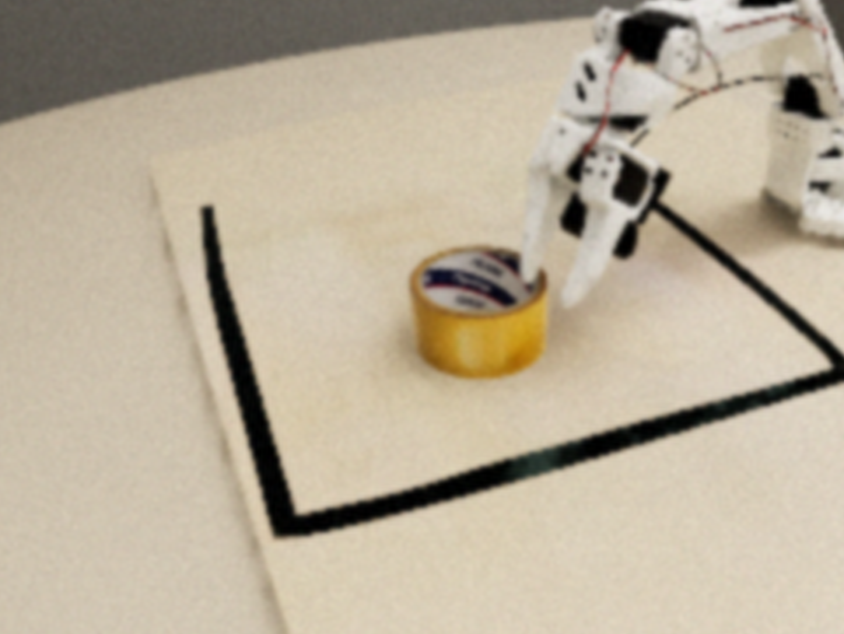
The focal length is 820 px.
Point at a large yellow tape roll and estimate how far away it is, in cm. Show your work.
Pixel: (516, 317)
Endpoints: (410, 311), (545, 311)
Size in the image = 545 - 410 = 135 px
True size ≈ 8.6 cm
Distance = focal length * true size / size in the image = 820 * 8.6 / 135 = 52.2 cm
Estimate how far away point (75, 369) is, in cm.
60.4
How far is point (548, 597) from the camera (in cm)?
39.0
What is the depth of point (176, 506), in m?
0.481
